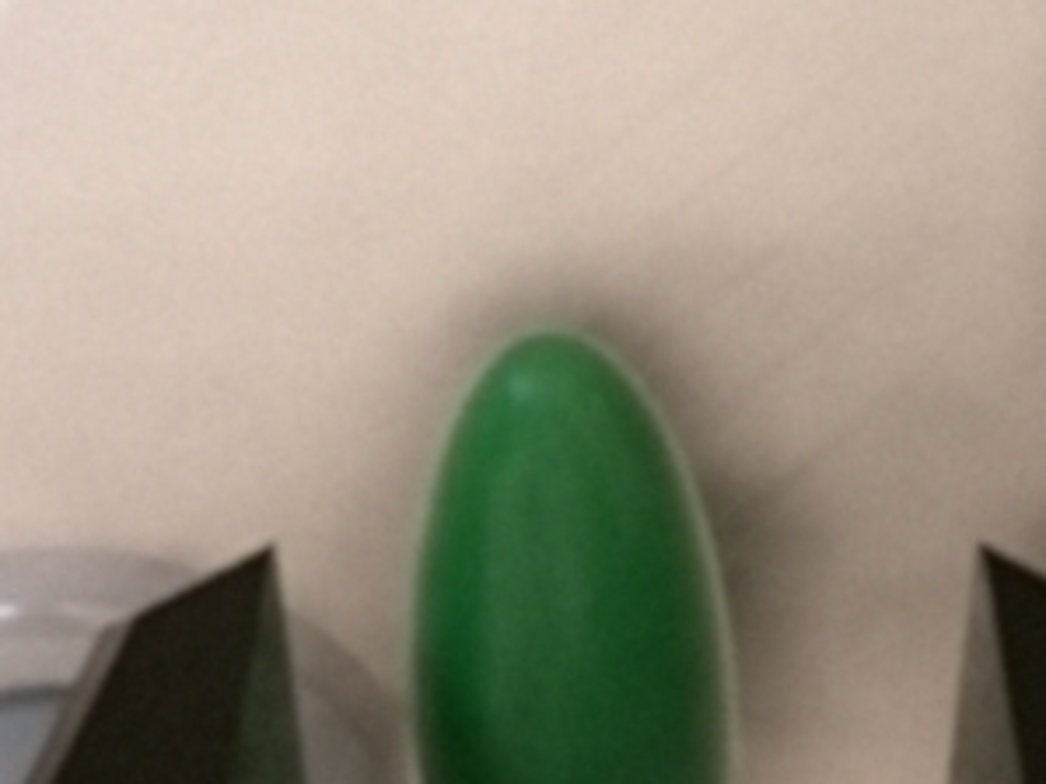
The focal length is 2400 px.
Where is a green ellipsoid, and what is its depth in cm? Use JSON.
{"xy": [561, 456], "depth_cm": 13.0}
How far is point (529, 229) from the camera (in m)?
0.14
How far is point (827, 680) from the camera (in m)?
0.16
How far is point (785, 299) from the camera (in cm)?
14.0
